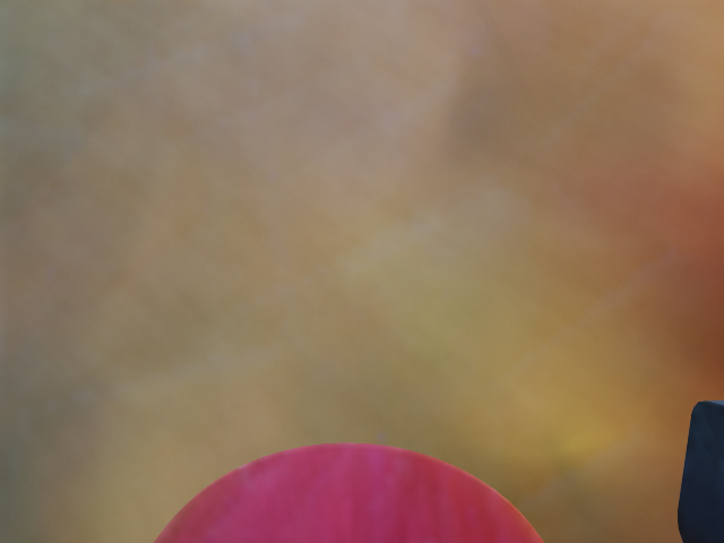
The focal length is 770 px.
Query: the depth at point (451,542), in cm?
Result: 6.9 centimetres
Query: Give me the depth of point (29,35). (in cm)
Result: 35.6 centimetres
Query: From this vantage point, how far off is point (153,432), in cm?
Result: 25.3 centimetres
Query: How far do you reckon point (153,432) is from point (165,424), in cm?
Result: 0.5 centimetres
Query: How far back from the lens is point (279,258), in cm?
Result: 26.7 centimetres
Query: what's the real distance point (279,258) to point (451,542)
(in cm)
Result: 20.3 centimetres
